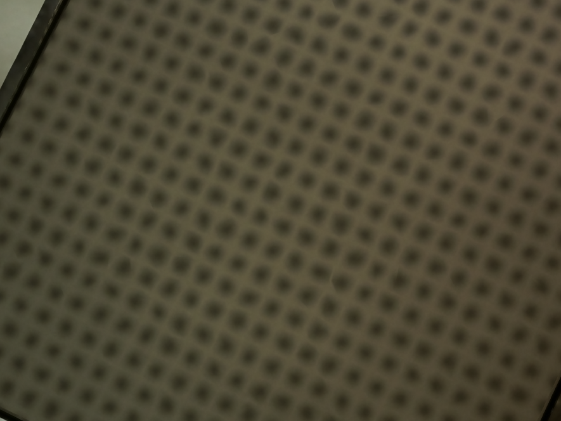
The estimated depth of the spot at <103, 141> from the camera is seventy-four centimetres.
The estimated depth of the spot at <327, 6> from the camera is seventy-four centimetres.
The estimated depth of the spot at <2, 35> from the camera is one hundred twenty-eight centimetres.
